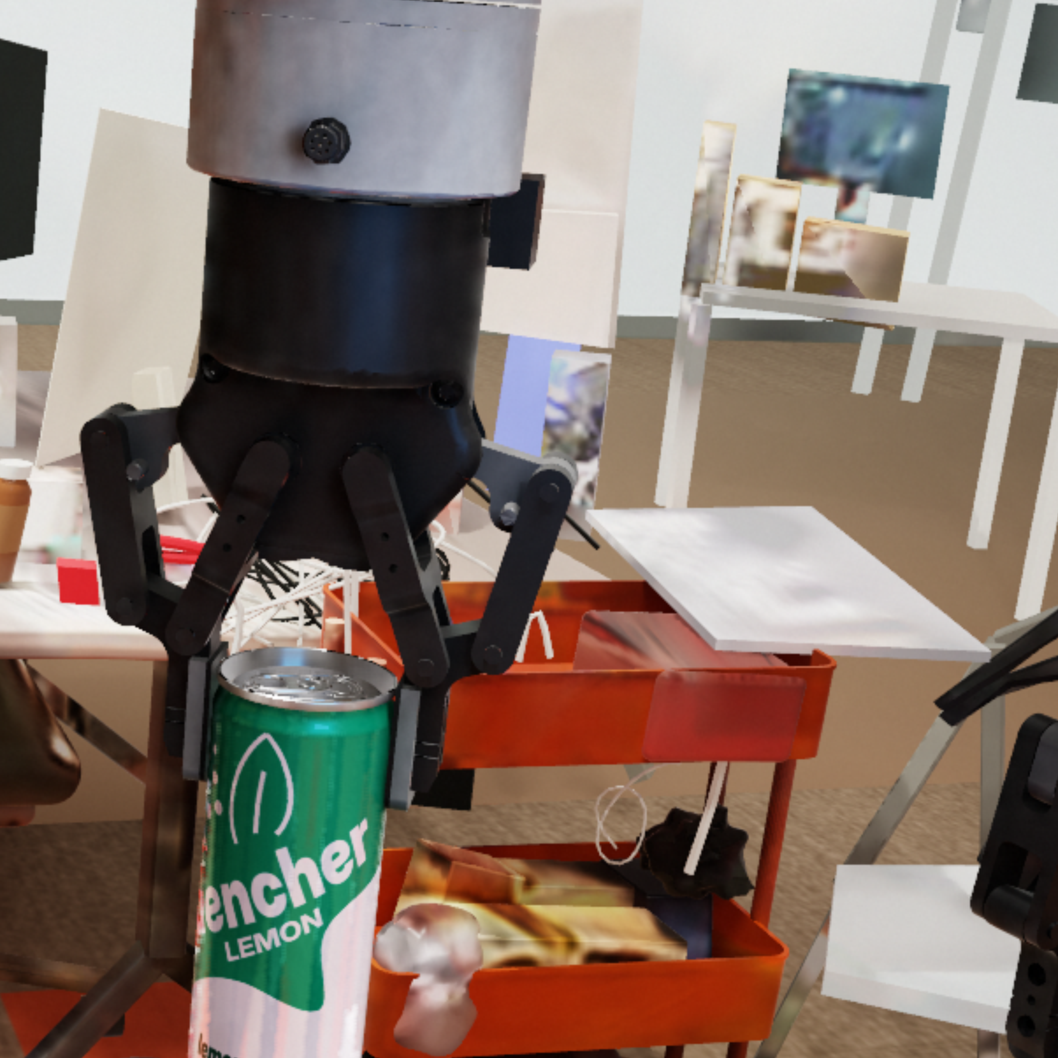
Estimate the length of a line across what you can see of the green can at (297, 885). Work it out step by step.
Physical span ≈ 5.1 cm
Edge pixels: (200, 877), (377, 892)
Span in pixels = √((377 - 200)² + (892 - 877)²) = 178 px
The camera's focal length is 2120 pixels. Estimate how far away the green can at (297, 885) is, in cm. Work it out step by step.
Depth = focal length · physical span / span in pixels = 2120 · 5.1 / 178 = 60.7 cm
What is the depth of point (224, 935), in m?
0.609
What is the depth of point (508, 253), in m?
0.608
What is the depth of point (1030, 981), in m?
0.595
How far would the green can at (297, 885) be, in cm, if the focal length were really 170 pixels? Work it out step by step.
Depth = focal length · physical span / span in pixels = 170 · 5.1 / 178 = 4.9 cm
